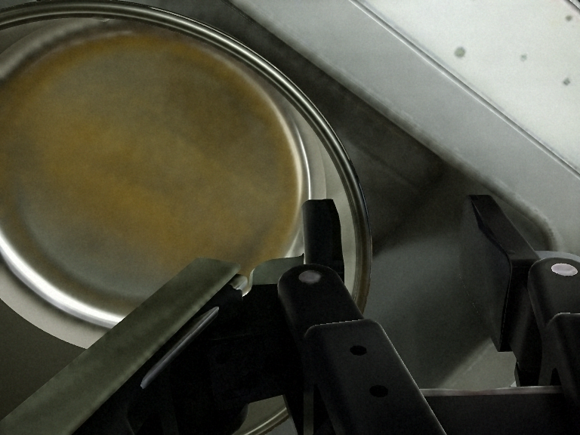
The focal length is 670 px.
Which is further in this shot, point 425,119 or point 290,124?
point 290,124

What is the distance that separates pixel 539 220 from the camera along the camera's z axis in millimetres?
160

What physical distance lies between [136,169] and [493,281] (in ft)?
0.413

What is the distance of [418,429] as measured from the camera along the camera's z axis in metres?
0.082

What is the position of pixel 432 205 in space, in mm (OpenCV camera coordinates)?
(47, -4, 224)

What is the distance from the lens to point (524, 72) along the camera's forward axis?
0.148 m

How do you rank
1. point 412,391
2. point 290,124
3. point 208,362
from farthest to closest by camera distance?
point 290,124
point 208,362
point 412,391

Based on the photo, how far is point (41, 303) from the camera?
0.234 m

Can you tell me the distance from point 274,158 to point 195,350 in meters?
0.117

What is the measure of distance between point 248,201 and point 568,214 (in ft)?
0.345

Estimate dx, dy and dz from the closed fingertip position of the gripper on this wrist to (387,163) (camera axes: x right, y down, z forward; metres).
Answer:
(0.006, -0.021, 0.055)

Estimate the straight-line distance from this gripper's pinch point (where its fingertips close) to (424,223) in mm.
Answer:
54

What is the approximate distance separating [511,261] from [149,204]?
13.1cm

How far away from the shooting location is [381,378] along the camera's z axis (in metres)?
0.090

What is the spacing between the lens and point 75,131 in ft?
0.708

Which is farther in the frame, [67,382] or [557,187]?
[557,187]

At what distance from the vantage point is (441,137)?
0.151 metres

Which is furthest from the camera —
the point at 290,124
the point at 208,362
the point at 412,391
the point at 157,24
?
the point at 290,124

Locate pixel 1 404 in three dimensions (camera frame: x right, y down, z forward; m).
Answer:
(-0.083, 0.054, 0.195)

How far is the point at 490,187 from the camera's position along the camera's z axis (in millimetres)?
157

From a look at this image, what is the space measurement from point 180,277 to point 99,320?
0.442ft

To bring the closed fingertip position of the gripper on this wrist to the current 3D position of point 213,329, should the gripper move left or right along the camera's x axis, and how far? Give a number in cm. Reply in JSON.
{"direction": "left", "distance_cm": 4.0}

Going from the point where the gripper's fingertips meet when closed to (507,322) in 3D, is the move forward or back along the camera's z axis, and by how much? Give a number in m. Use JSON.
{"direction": "back", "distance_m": 0.033}

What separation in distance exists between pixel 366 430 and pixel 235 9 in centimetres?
15.2

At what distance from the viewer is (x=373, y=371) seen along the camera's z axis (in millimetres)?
91

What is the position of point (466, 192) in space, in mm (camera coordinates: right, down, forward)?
(55, -8, 209)
